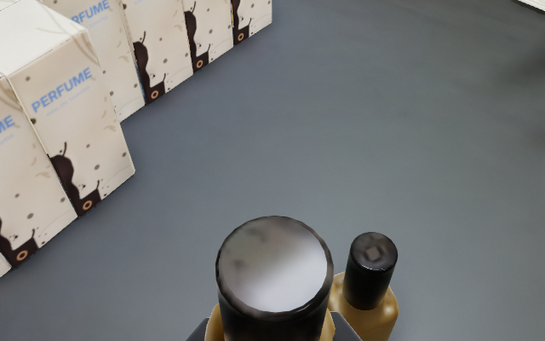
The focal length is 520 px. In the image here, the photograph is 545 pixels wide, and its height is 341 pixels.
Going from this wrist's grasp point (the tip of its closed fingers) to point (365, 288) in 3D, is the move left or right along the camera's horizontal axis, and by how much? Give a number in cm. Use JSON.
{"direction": "right", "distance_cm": 3.2}

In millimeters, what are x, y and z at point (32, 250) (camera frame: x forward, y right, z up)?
(241, -112, -37)

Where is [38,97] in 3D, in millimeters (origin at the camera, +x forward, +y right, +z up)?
(201, -91, 28)

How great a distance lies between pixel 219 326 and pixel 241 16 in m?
0.269

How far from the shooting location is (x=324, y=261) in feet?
0.222

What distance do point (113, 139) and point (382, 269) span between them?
5.74 inches

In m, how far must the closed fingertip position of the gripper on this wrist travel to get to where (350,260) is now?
0.064

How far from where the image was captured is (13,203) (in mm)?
218

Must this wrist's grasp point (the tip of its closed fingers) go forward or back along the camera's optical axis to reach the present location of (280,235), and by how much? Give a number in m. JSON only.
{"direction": "back", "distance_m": 0.044}

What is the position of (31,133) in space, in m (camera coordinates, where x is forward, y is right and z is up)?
(0.208, -0.097, 0.015)

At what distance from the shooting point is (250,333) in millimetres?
67

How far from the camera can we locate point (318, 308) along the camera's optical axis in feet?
0.214

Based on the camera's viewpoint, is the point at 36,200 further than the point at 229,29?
No

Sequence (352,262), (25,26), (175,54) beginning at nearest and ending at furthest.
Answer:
(352,262) < (25,26) < (175,54)

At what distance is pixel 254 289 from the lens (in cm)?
6.5

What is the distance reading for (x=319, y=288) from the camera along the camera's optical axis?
6.5 centimetres

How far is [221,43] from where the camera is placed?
330mm

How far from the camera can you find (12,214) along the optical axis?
220 millimetres

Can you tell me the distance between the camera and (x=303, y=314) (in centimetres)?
6.3

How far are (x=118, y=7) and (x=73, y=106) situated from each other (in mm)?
68

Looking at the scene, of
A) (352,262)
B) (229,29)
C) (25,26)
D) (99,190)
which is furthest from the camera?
(229,29)

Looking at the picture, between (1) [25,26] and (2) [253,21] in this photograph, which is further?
(2) [253,21]

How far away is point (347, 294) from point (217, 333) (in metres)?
0.101

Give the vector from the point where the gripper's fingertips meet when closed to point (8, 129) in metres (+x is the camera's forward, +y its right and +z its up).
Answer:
(0.085, -0.101, 0.052)

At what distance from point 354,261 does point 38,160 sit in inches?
5.49

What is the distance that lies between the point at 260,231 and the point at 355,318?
0.129 meters

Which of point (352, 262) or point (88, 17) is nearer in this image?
point (352, 262)
